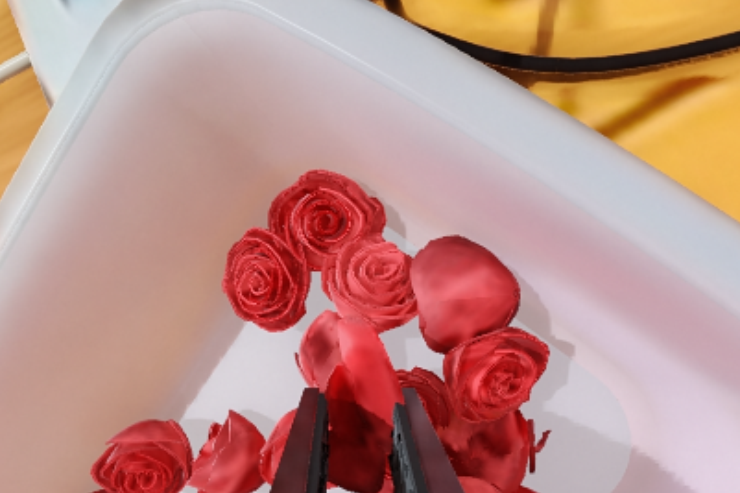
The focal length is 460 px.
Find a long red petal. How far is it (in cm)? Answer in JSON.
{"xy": [368, 370], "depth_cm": 11.9}
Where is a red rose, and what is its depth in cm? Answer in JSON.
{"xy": [270, 301], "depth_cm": 15.3}
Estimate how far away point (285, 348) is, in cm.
17.3
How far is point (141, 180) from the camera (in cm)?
12.7
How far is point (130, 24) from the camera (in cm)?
10.5
